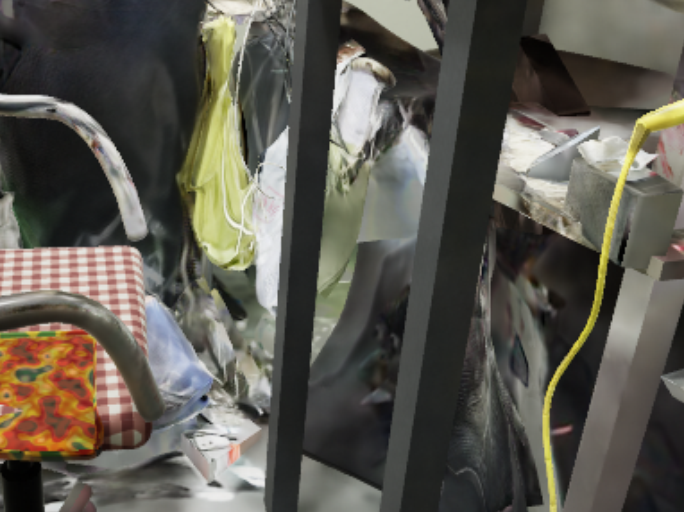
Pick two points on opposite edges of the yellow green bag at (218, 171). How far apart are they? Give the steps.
Physical span ≈ 42.6 cm
Edge pixels: (218, 16), (218, 266)
Span in the image = 266 - 16 = 250 px
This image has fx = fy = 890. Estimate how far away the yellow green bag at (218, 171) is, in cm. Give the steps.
Depth = focal length * physical span / span in the image = 890 * 42.6 / 250 = 151.7 cm
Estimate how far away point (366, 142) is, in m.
1.502
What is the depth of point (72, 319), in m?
0.734
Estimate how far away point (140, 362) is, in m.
0.802
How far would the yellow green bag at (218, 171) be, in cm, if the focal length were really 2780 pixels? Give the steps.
Depth = focal length * physical span / span in the image = 2780 * 42.6 / 250 = 473.7 cm
